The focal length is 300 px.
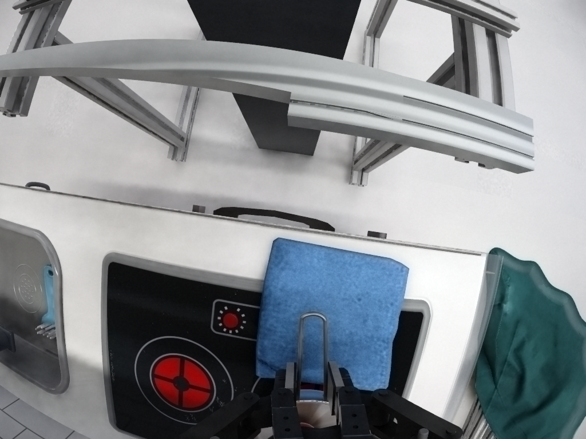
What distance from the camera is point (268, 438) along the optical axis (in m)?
0.110

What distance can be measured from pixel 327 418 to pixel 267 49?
0.271 m

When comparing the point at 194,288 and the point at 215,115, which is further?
the point at 215,115

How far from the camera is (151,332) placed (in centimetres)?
22.2

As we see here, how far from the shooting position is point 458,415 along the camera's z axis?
2.474 feet

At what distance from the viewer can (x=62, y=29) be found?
2.483ft

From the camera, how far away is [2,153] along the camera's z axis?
0.757m

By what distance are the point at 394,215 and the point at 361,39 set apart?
20.45 inches

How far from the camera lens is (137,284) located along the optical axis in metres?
0.222

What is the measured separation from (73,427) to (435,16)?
1.279 metres

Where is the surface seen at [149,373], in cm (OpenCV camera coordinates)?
(-12.7, 13.6, 22.1)

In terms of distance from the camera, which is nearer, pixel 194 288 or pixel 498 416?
pixel 194 288

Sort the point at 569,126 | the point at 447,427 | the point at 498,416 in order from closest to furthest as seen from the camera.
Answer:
the point at 447,427, the point at 498,416, the point at 569,126

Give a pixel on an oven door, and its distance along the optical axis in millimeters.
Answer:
(231, 212), 401 millimeters

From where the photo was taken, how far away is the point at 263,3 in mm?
198

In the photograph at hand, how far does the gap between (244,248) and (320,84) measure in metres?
0.130

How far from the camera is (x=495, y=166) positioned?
0.601 ft

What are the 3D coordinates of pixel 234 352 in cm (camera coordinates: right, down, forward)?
(-4.6, 10.7, 22.1)
